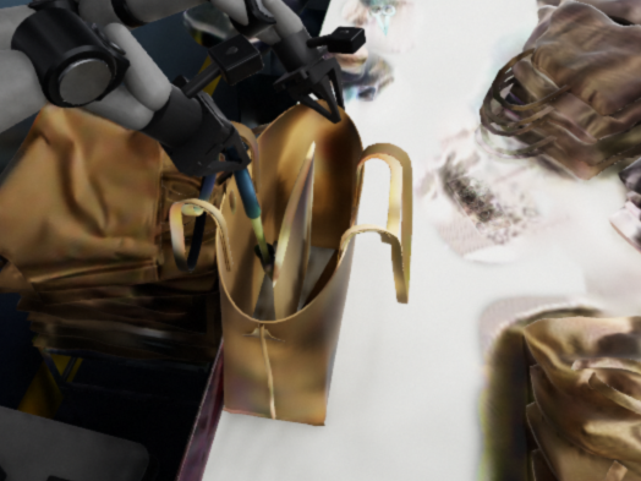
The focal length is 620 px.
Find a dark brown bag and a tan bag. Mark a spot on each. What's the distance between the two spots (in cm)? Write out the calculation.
Dark brown bag: at (620, 76), depth ≈ 130.0 cm
Tan bag: at (300, 191), depth ≈ 84.4 cm
Offset in the image plane ≈ 68.2 cm
Depth offset = 130.0 - 84.4 = 45.6 cm
Total distance = √(offset in the image plane² + depth offset²) = √(68.2² + 45.6²) = 82.0 cm
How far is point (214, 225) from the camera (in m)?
1.238
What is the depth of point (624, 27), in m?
1.440
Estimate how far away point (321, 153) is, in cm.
101.1
